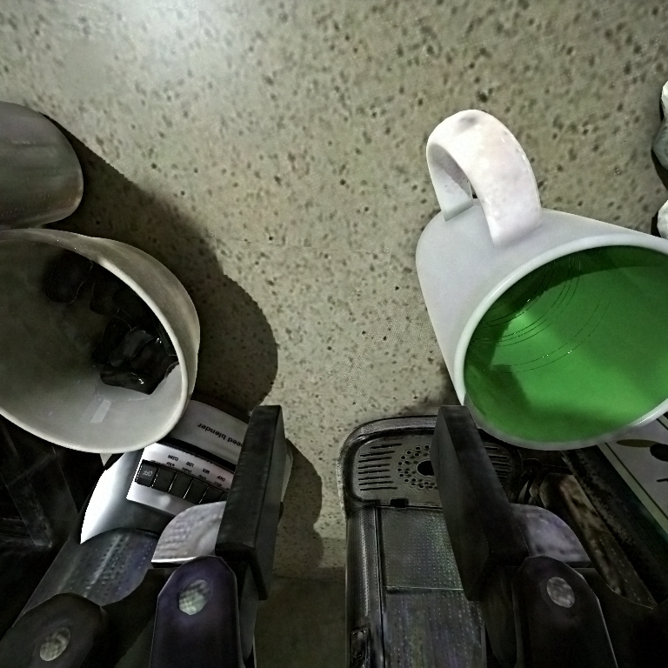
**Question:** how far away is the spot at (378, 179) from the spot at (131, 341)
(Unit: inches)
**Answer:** About 8.7 inches apart.

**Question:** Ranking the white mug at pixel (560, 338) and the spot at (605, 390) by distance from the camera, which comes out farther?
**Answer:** Looks like the white mug at pixel (560, 338).

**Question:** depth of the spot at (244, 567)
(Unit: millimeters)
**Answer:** The camera is 64 millimeters from the spot at (244, 567).

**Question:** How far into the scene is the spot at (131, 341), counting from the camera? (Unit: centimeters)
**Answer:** Roughly 27.7 centimeters.

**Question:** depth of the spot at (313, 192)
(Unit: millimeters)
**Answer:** Looks like 244 millimeters.

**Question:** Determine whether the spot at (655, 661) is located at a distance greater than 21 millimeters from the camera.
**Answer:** yes

